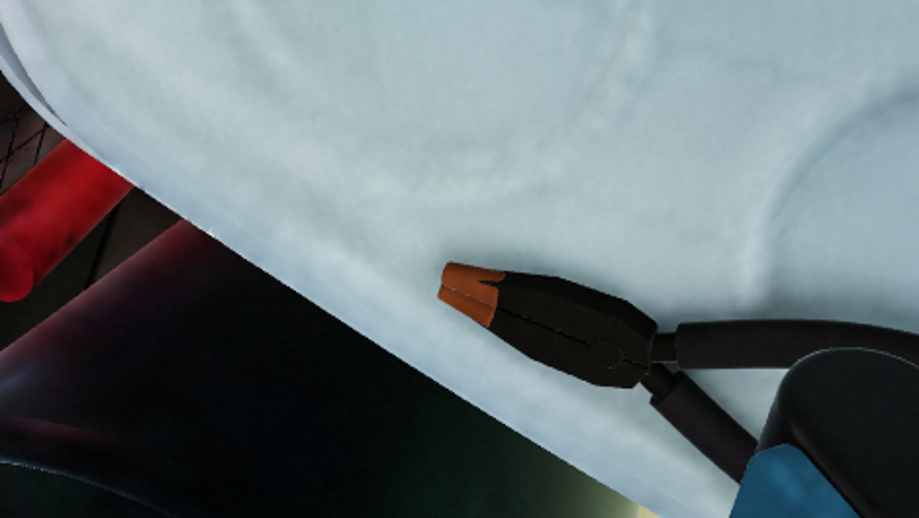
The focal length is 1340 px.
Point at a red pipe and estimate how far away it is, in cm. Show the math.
Location: (20, 259)
Endpoints: (9, 190), (70, 252)
Span in the image = sqrt((70 - 9)**2 + (252 - 190)**2) = 87 px
True span ~ 7.0 cm
Distance from the camera = focal length * true span / span in the image = 1340 * 7.0 / 87 = 107.8 cm
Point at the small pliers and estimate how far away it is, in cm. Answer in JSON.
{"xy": [524, 320], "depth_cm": 22.8}
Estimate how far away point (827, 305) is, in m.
0.214
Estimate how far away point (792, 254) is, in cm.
21.2
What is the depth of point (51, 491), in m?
1.008
